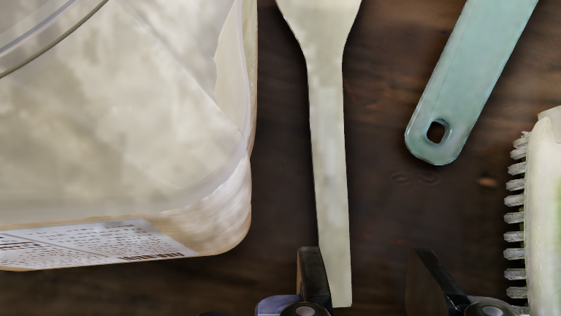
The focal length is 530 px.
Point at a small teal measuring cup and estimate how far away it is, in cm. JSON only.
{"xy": [461, 63], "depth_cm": 18.9}
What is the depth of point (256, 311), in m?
0.130
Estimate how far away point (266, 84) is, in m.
0.201
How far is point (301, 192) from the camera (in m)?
0.191
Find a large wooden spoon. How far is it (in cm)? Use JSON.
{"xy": [325, 28], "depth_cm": 20.2}
